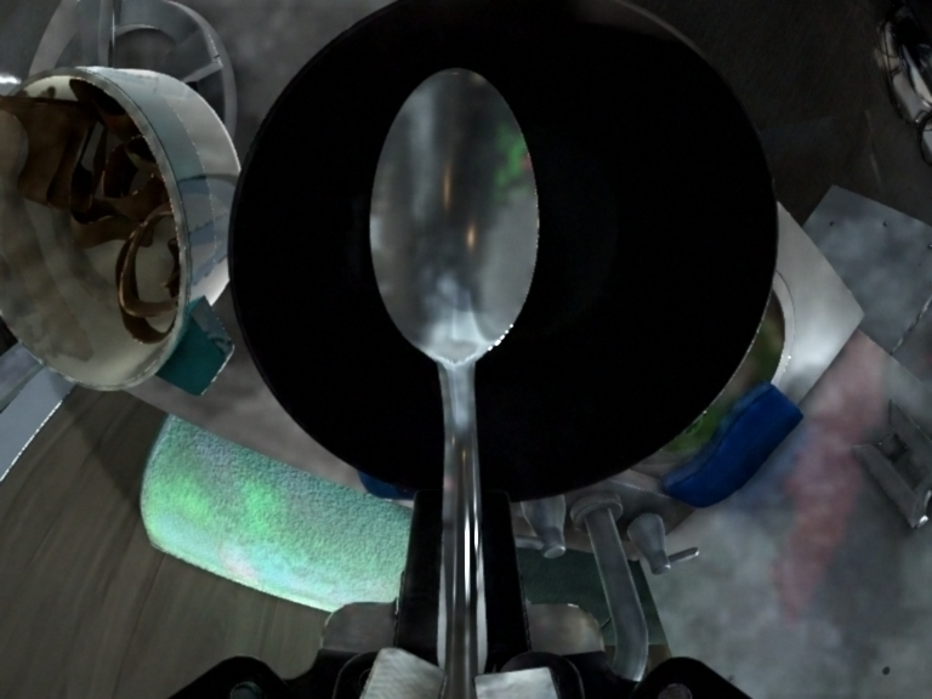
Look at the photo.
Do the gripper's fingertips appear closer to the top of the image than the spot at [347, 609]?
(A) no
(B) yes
(B) yes
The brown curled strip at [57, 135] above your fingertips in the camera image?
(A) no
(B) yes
(B) yes
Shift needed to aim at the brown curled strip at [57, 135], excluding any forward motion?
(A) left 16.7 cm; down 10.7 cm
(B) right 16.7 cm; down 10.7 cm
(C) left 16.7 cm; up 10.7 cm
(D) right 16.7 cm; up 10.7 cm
(C) left 16.7 cm; up 10.7 cm
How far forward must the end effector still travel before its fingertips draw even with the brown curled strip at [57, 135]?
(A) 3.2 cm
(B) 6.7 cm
(B) 6.7 cm
